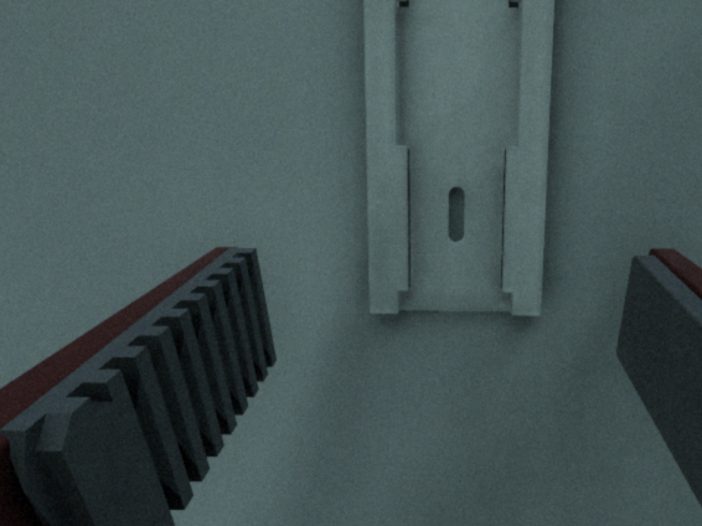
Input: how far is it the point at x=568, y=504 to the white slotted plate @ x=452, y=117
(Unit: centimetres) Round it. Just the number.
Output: 10
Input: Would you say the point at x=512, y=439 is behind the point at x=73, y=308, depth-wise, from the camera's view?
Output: No.
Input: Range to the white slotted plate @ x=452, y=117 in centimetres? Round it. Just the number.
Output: 11
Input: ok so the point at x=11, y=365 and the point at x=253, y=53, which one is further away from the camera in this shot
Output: point at x=11, y=365
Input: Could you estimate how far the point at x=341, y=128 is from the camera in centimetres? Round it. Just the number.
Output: 12
